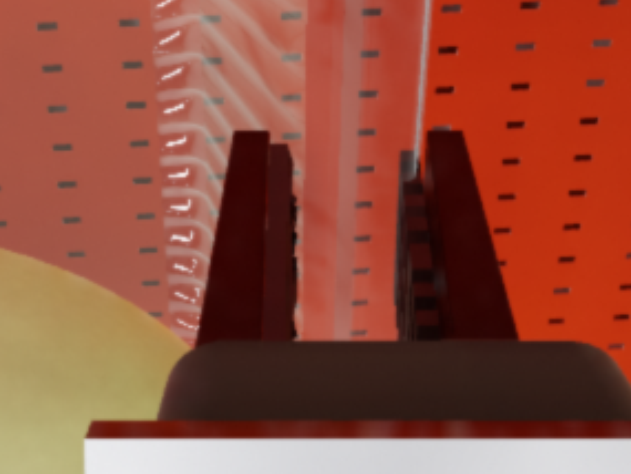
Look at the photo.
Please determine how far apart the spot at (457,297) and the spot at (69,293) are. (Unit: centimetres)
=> around 6.3 centimetres
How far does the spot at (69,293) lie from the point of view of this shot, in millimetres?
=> around 179 millimetres
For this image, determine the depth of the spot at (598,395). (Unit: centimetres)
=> around 6.7 centimetres
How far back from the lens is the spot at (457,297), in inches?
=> around 5.2 inches
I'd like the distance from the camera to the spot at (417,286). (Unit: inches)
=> around 5.3 inches
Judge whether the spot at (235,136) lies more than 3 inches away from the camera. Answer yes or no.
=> yes
